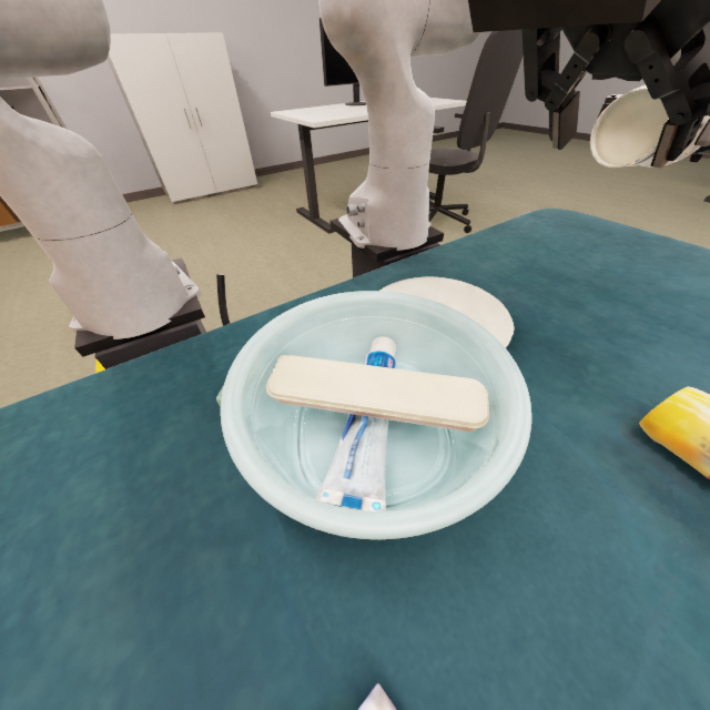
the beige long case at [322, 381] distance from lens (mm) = 289
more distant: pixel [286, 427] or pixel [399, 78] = pixel [399, 78]
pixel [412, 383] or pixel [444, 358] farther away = pixel [444, 358]
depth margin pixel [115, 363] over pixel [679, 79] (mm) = 271
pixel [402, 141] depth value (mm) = 501
